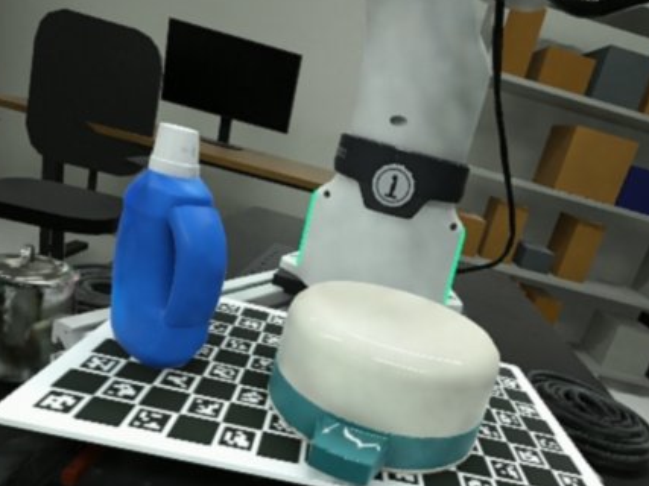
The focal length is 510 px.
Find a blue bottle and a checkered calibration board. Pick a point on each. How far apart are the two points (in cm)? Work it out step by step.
Blue bottle: at (177, 239), depth ≈ 24.5 cm
Checkered calibration board: at (87, 383), depth ≈ 24.8 cm
Offset across the image ≈ 8.3 cm
Depth offset = 24.8 − 24.5 = 0.3 cm
Straight-line distance = √(offset across the image² + depth offset²) = √(8.3² + 0.3²) = 8.3 cm
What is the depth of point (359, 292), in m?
0.301
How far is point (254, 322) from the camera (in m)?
0.373
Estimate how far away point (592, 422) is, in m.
0.435
